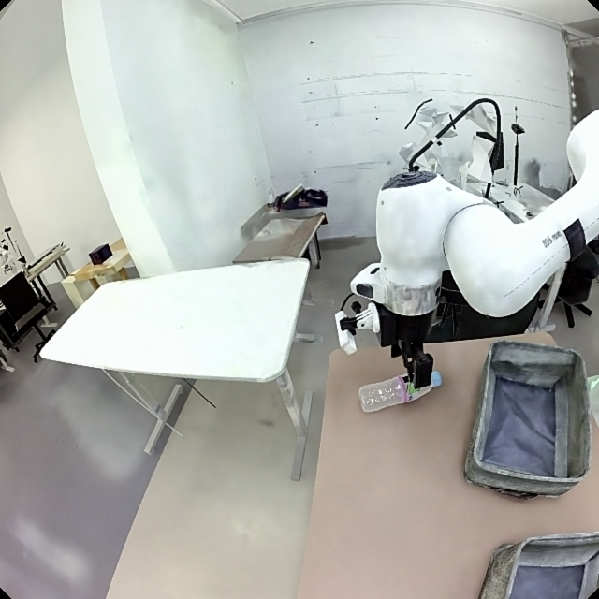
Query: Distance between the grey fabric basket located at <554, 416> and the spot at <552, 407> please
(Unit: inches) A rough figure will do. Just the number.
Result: 1
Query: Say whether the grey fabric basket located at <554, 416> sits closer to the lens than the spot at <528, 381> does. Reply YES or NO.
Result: YES.
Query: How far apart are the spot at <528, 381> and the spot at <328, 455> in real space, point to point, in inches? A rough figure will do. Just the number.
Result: 18
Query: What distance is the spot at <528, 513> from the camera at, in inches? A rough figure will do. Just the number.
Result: 10
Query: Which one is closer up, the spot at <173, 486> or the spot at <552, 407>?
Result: spot at <552, 407>
